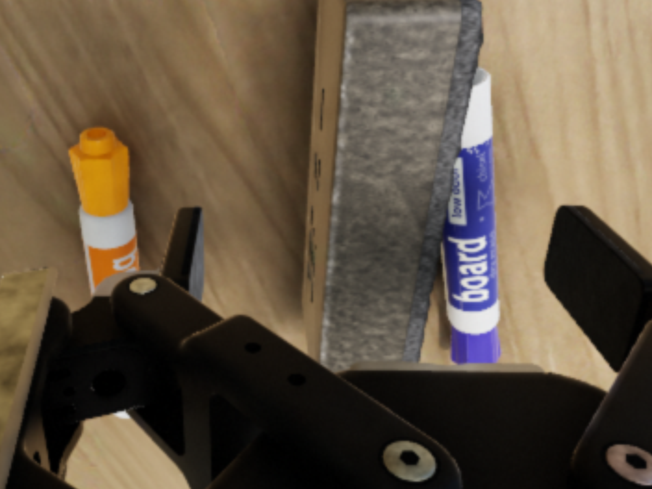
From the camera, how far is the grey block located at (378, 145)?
Maybe 15.0 cm.
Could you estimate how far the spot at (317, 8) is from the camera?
It's about 17.9 cm away.
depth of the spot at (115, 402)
11.3 cm or so.
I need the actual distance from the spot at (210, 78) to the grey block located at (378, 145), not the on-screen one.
Roughly 6.6 cm in a straight line.
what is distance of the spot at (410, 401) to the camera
Close to 9.6 cm.
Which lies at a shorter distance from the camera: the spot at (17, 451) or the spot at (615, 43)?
The spot at (17, 451), it seems.
